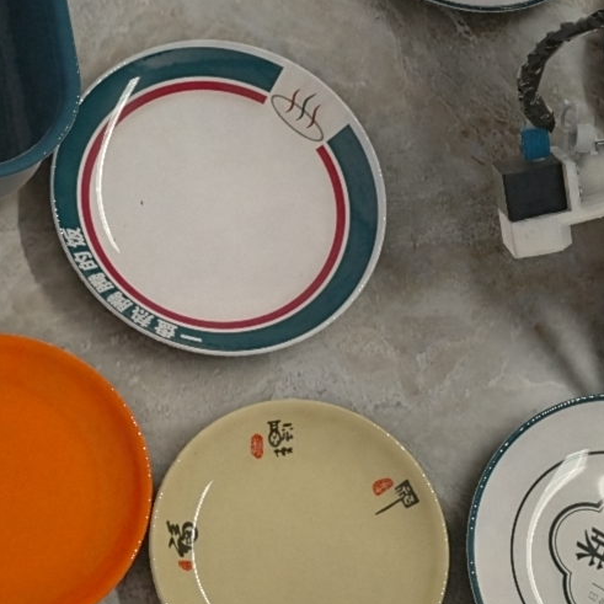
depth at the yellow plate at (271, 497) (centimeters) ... 79.1
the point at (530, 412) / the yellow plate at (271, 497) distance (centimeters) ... 15.4
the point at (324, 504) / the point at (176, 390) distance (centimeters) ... 9.6
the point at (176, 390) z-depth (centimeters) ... 80.4
